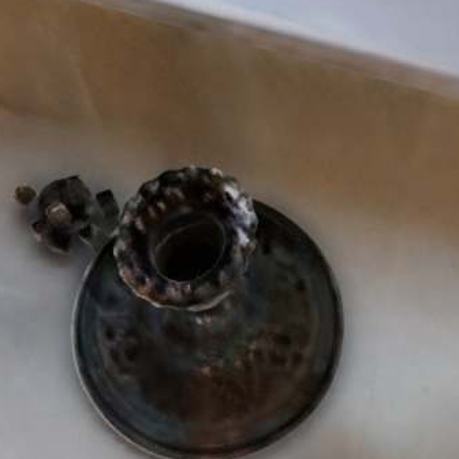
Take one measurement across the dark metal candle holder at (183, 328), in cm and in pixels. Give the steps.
Physical size: about 9.6 cm
Edges: (124, 436), (286, 217)
Apparent size = sqrt((286 - 124)^2 + (436 - 217)^2) = 272 px
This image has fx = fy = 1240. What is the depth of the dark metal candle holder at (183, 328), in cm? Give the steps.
Distance = focal length * physical size / apparent size = 1240 * 9.6 / 272 = 43.8 cm
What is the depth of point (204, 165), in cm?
45.1
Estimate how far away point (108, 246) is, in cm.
43.8
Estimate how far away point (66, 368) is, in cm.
42.9
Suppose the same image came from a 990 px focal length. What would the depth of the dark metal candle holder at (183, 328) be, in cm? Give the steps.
Distance = focal length * physical size / apparent size = 990 * 9.6 / 272 = 34.9 cm
